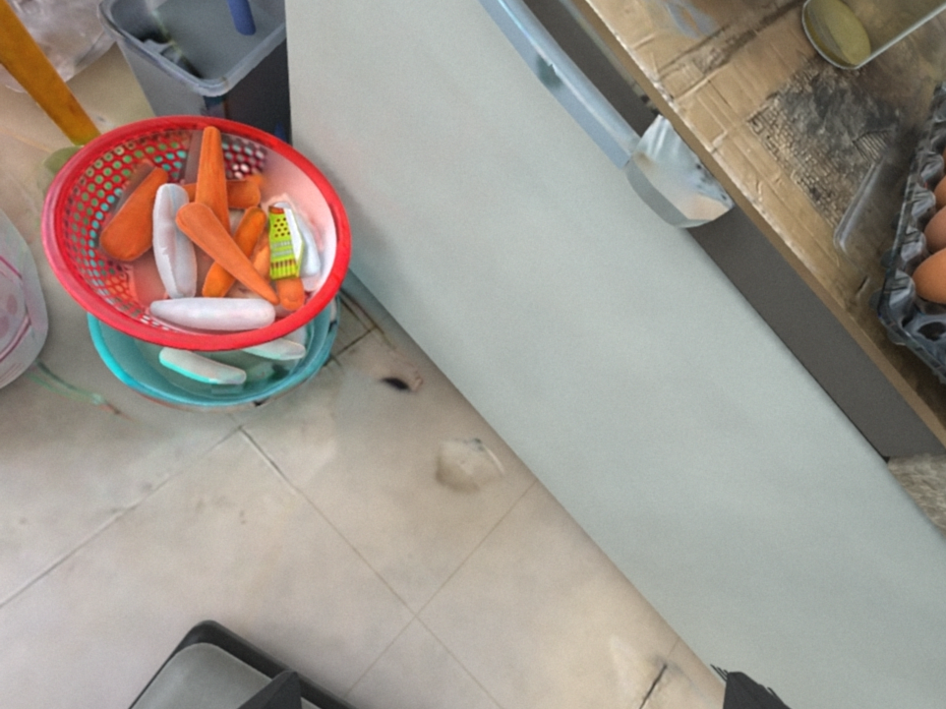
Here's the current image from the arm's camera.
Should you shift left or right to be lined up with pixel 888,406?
right
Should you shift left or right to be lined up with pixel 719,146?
right
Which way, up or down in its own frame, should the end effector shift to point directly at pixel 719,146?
up
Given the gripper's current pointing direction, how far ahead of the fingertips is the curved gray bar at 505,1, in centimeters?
30.1
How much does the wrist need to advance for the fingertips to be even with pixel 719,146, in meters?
0.300
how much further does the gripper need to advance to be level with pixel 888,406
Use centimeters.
28.0
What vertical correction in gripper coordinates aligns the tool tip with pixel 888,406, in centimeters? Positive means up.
-3.2
